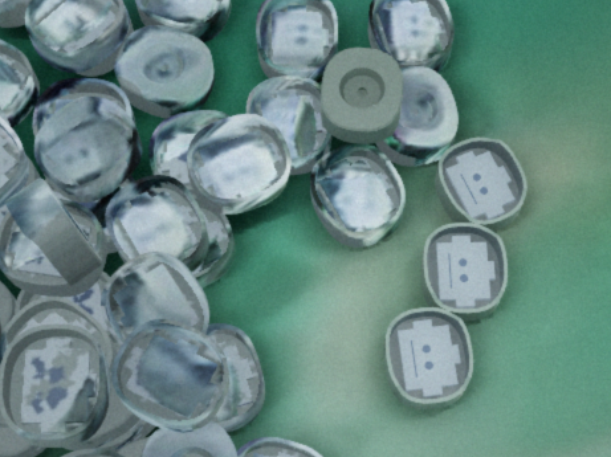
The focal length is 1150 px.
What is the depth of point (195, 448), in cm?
31.3
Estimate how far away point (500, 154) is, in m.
0.366
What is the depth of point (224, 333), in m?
0.343
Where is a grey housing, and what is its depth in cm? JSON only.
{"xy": [355, 106], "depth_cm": 35.3}
